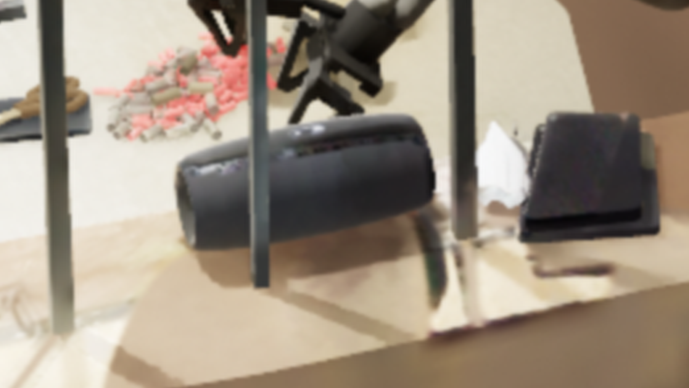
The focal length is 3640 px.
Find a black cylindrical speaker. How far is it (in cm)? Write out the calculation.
Location: (333, 188)
Endpoints: (335, 119), (356, 226)
Apparent size = sqrt((356 - 335)^2 + (226 - 119)^2) = 109 px
Actual size ≈ 9.5 cm
Distance from the camera = focal length * actual size / apparent size = 3640 * 9.5 / 109 = 317.2 cm
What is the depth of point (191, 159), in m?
3.150
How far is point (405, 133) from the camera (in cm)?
316.1
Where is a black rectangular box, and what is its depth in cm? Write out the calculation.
Location: (592, 183)
Endpoints: (533, 171), (641, 171)
Apparent size = 641 - 533 = 108 px
Actual size ≈ 9.5 cm
Distance from the camera = focal length * actual size / apparent size = 3640 * 9.5 / 108 = 320.2 cm
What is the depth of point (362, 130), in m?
3.159
